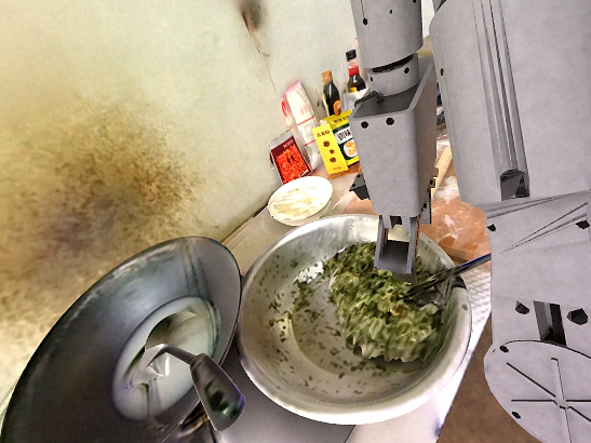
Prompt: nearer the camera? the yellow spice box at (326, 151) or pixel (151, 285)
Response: Pixel (151, 285) is closer to the camera.

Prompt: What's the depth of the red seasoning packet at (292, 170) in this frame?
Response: Its depth is about 78.3cm.

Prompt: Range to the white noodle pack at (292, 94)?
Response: Around 71.6cm.

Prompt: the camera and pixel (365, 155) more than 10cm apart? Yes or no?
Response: yes

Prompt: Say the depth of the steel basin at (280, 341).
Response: Close to 42.7cm.

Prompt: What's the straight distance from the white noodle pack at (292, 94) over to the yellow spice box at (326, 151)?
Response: Around 18.8cm.

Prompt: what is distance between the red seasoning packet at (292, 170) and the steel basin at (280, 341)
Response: Close to 50.9cm.

